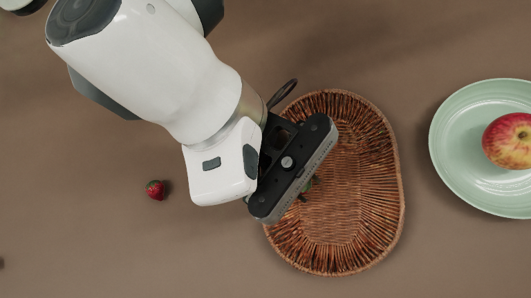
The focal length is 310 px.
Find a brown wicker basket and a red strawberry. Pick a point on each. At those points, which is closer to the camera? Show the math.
Brown wicker basket: pixel (332, 222), depth ≈ 46.3 cm
Red strawberry: pixel (155, 192), depth ≈ 52.2 cm
Compare the depths: 46.3 < 52.2
Closer: brown wicker basket
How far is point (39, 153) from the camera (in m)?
0.641
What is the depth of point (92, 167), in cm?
60.1
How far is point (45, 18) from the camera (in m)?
0.746
